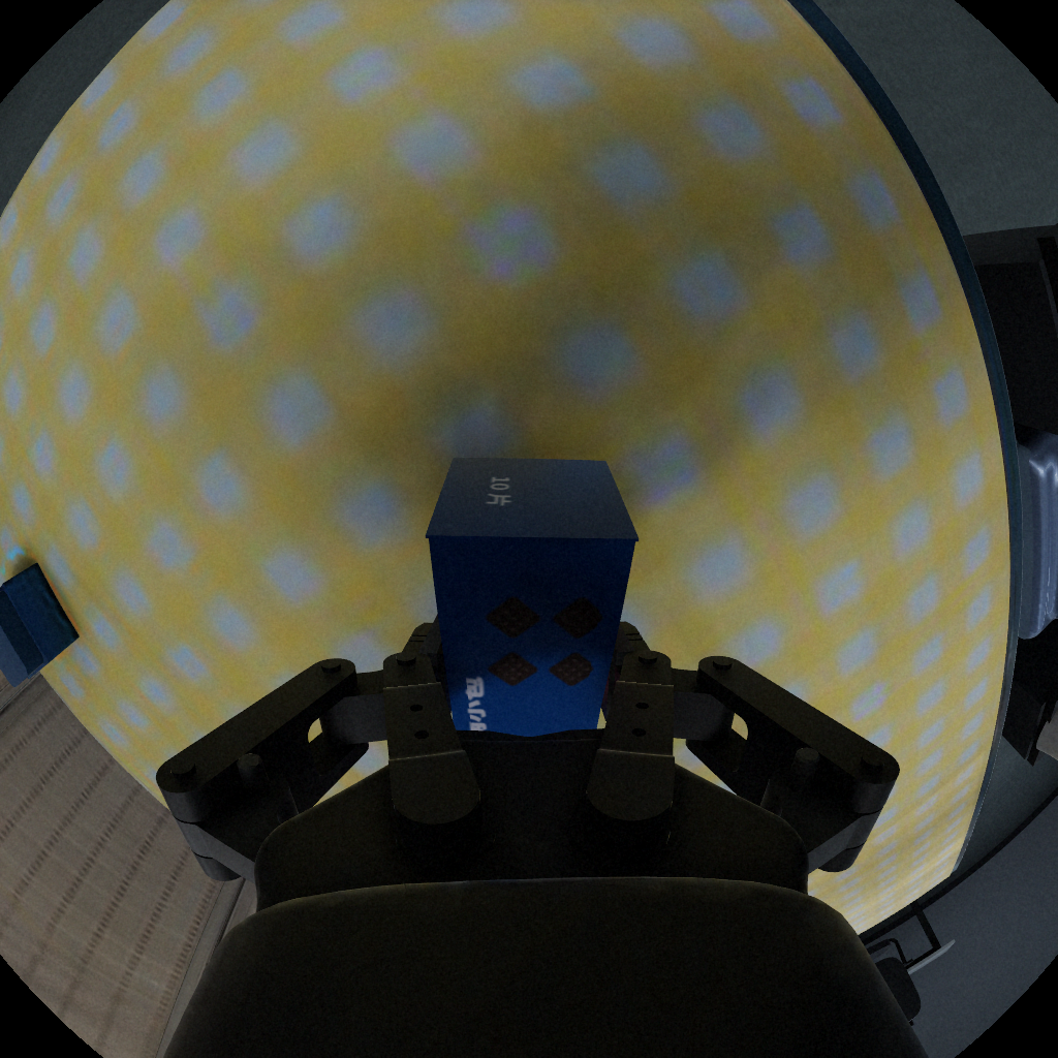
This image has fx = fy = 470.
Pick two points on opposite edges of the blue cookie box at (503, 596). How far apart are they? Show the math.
Actual size ~ 4.4 cm
Edges: (435, 595), (623, 599)
Apparent size = sqrt((623 - 435)**2 + (599 - 595)**2) = 188 px
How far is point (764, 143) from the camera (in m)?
0.136
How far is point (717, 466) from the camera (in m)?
0.188
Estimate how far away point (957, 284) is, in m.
0.150
